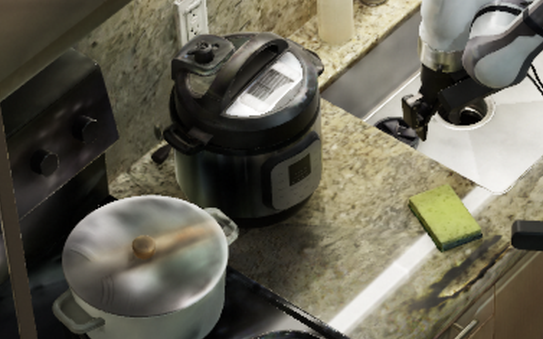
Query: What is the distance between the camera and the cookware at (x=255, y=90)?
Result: 4.1 m
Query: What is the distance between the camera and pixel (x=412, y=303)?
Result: 4.1 m
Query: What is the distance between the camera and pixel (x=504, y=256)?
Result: 4.1 m
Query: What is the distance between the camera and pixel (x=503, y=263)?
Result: 4.1 m
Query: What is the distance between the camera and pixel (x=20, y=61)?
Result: 3.2 m
